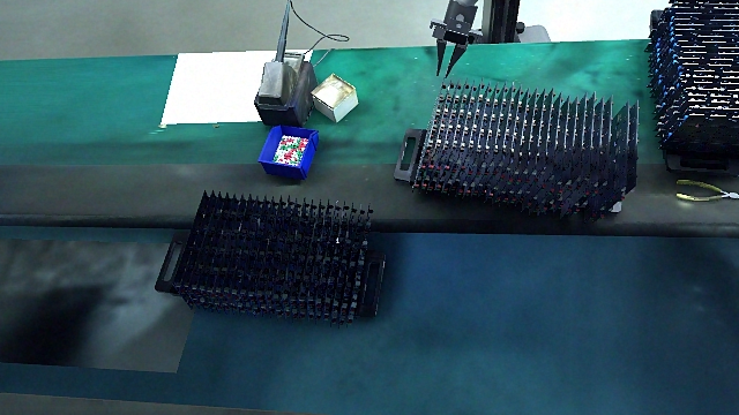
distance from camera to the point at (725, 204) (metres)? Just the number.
1.11

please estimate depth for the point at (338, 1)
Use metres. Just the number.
2.62

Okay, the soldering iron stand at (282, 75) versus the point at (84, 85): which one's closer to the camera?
soldering iron stand at (282, 75)

